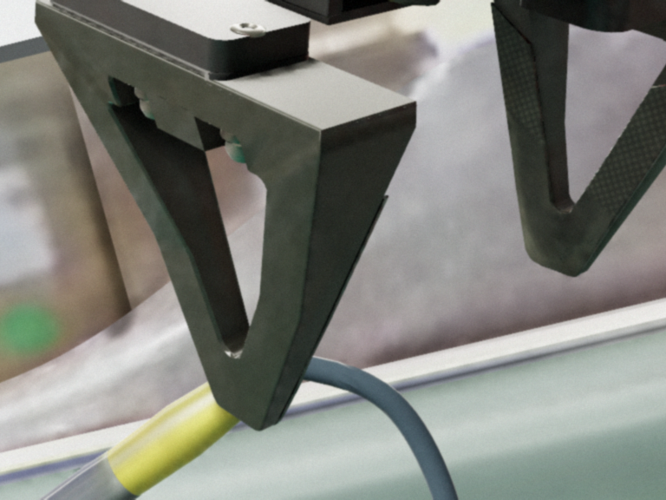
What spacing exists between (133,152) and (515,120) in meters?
0.11

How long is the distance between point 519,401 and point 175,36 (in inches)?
22.40

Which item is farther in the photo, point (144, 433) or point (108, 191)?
point (108, 191)

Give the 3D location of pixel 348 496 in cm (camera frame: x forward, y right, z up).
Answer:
(67.1, 0.7, -12.0)

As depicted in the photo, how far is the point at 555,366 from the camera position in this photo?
2.601ft

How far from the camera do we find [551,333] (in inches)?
32.40

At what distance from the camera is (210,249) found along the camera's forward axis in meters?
0.24

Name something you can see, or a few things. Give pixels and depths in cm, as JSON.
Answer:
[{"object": "soldering iron cord", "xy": [434, 460], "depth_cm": 35.1}]

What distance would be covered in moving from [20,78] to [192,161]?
0.69m

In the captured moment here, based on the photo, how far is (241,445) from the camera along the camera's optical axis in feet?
2.60

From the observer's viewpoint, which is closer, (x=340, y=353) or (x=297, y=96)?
(x=297, y=96)

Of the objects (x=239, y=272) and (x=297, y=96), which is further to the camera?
(x=239, y=272)

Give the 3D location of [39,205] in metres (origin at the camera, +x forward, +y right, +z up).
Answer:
(0.918, -0.195, 0.030)

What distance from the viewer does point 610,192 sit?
0.984 feet

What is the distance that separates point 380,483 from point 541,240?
0.38 meters

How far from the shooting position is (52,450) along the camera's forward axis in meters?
0.84

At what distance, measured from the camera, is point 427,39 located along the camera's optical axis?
2.852ft

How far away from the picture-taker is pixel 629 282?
85.2 cm
